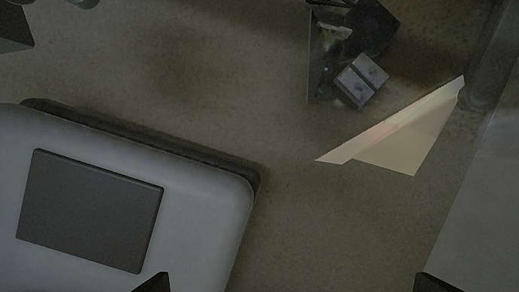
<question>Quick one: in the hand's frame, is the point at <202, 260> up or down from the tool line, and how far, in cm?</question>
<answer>19.3 down</answer>
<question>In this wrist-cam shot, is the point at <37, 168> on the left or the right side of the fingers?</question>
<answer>left</answer>
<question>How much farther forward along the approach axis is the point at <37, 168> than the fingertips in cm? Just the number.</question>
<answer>24.6</answer>
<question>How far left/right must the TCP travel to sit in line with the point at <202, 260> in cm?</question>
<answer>10.9 left</answer>
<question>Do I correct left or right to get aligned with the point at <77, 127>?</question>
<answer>left</answer>
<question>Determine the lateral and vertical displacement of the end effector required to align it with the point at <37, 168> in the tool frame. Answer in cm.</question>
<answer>34.6 left and 4.3 down</answer>
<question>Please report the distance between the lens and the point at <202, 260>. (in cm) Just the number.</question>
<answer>35.5</answer>
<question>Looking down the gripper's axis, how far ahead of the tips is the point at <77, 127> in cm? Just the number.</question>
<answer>29.2</answer>
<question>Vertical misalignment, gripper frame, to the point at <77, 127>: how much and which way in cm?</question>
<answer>1.1 up</answer>
